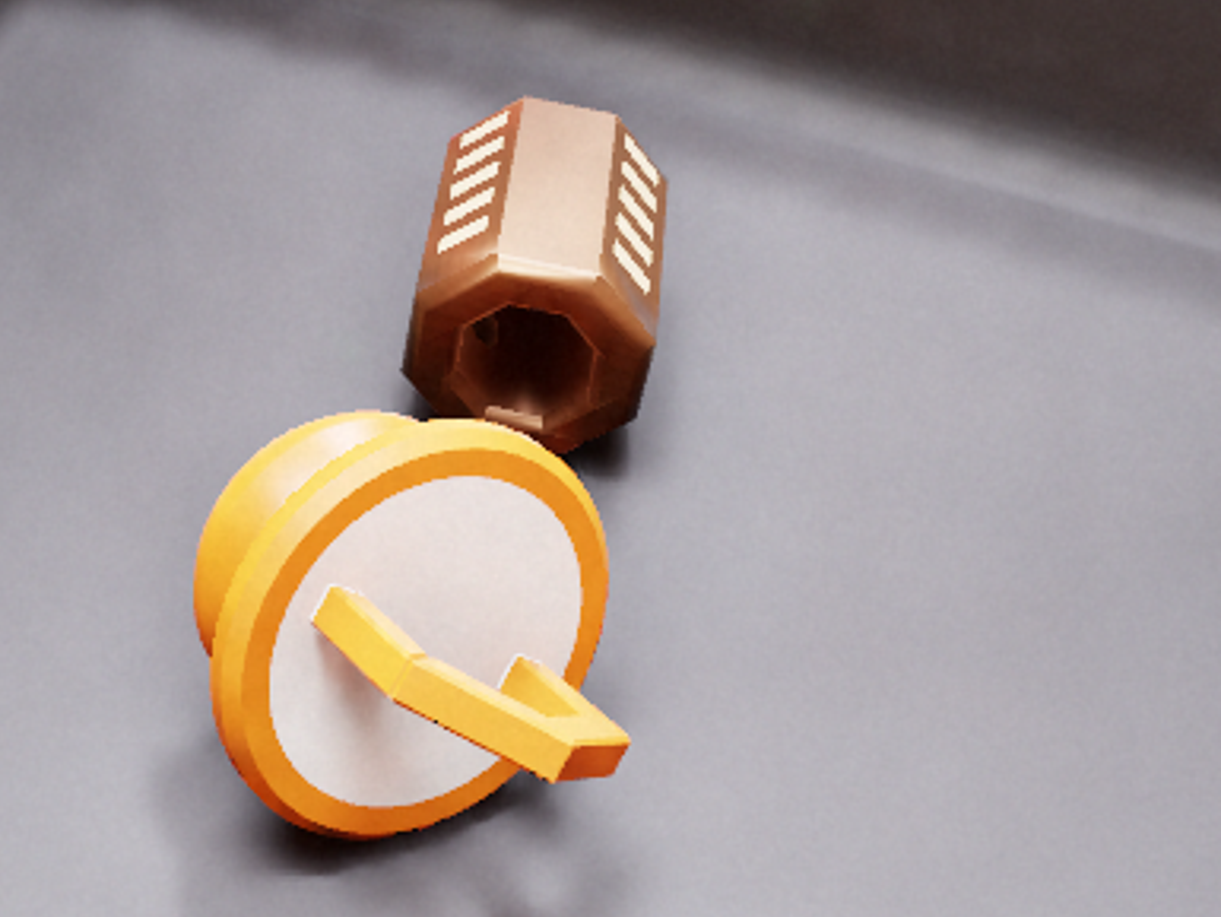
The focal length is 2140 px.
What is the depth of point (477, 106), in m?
0.225
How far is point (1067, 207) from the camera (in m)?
0.223
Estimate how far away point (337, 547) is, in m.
0.136
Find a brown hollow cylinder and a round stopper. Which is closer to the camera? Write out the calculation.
Brown hollow cylinder: pixel (531, 188), depth ≈ 17.8 cm
Round stopper: pixel (382, 563), depth ≈ 13.9 cm
Compare the depths: 13.9 < 17.8
Answer: round stopper
